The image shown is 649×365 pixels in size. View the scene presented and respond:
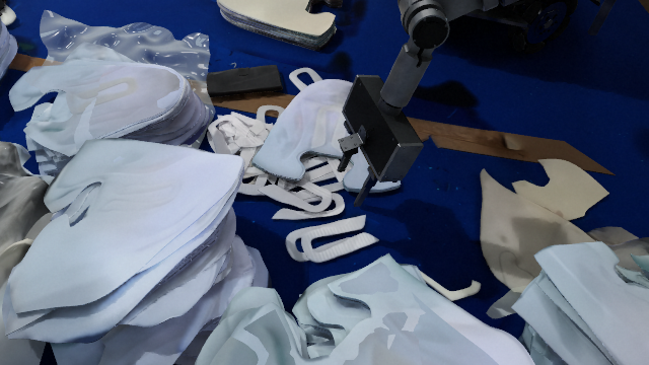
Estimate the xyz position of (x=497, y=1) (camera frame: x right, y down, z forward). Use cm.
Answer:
(22.2, -23.2, 60.6)

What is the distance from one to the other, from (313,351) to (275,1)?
37.58 inches

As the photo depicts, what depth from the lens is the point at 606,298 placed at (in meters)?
0.603

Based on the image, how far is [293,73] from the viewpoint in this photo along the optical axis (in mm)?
1129

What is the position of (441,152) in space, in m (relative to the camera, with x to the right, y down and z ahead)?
(0.245, -0.063, 0.991)

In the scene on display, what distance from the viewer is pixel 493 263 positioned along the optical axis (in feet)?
2.718

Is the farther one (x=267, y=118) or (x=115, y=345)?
(x=267, y=118)

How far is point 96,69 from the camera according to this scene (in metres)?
1.013

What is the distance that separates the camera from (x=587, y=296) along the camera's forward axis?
1.974ft

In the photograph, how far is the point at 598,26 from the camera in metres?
1.005

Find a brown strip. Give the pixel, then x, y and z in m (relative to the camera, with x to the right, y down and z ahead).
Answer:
(452, 134), at (0.277, -0.104, 1.021)

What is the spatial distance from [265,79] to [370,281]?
624mm

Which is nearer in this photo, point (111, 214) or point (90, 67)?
point (111, 214)

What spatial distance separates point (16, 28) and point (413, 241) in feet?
3.718

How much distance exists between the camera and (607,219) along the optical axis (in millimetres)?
898

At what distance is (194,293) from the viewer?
2.118 ft

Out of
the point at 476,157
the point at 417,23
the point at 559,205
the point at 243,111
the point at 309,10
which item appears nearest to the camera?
the point at 417,23

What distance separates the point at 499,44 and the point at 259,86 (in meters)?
0.635
